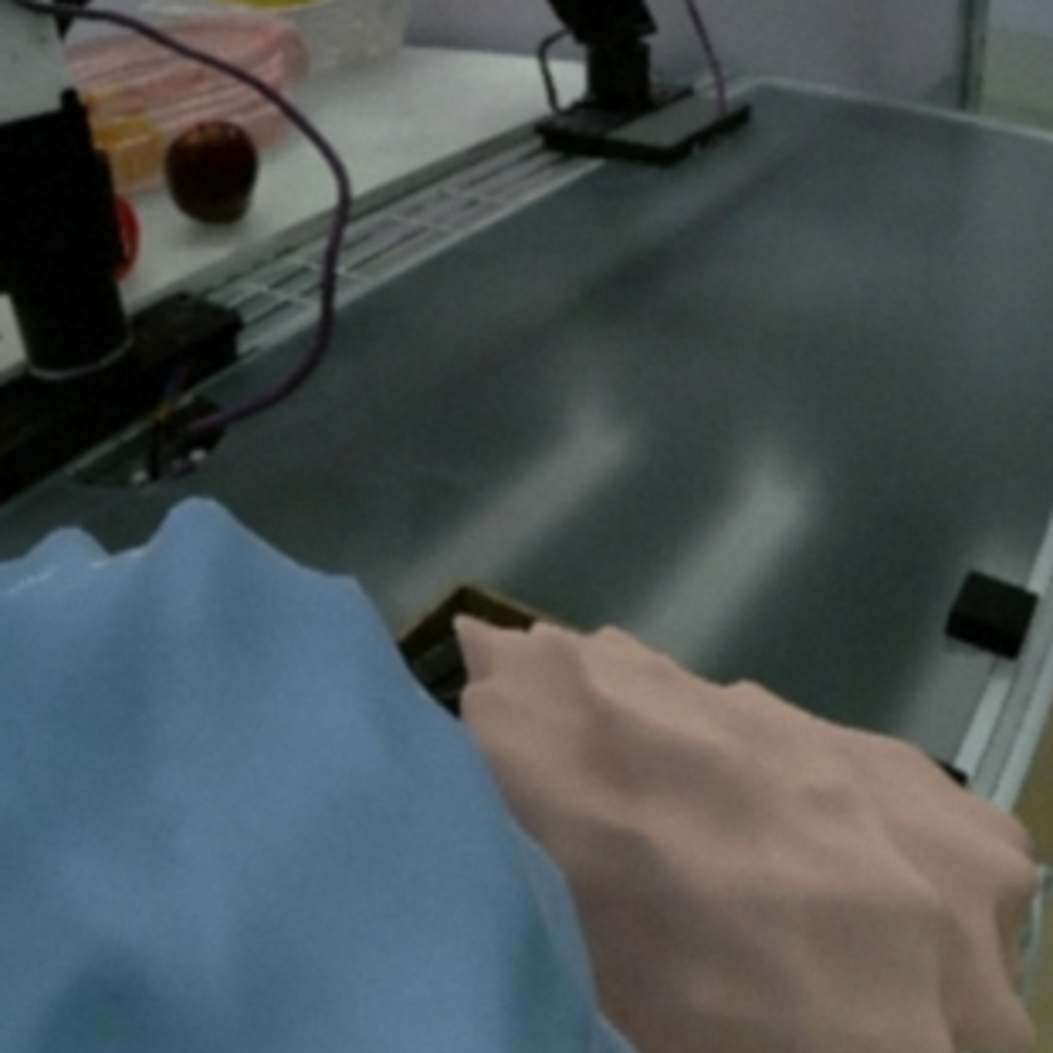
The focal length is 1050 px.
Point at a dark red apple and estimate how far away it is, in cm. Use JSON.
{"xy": [208, 170], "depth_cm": 77.0}
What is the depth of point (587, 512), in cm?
47.6
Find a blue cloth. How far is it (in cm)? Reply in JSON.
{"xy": [204, 756], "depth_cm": 12.7}
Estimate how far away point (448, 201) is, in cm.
83.3
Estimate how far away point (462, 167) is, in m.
0.953
